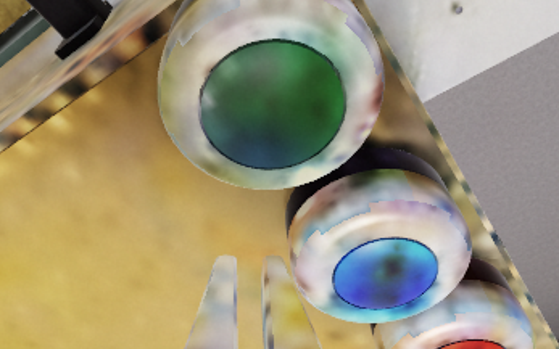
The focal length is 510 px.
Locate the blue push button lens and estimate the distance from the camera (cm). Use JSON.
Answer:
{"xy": [374, 266], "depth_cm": 19.5}

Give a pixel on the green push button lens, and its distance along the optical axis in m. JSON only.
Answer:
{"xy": [273, 124], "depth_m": 0.153}

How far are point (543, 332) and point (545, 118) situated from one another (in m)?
1.591

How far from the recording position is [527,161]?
180.1 cm

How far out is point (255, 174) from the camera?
0.549 feet

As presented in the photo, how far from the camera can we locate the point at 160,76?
5.90 inches

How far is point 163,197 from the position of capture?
0.717 feet

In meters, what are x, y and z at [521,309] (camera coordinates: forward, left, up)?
(0.239, -0.107, -0.060)

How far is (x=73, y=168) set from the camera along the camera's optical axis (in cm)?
20.6

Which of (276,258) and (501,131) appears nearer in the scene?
(276,258)

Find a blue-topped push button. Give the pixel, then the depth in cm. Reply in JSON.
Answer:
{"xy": [366, 187], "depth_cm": 19.0}

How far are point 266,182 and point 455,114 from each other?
1.606 metres

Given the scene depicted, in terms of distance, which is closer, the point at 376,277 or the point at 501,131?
the point at 376,277

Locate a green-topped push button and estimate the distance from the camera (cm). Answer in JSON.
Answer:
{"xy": [236, 16], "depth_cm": 13.7}

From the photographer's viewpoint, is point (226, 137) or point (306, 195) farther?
point (306, 195)

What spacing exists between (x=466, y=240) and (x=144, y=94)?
13.3cm

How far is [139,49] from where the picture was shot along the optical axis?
0.181 metres

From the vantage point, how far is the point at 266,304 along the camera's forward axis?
122 millimetres

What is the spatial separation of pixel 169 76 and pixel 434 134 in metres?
0.117

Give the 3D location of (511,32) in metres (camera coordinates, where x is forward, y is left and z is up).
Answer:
(0.636, -0.277, 0.171)

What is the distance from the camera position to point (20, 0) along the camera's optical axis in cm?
36.4
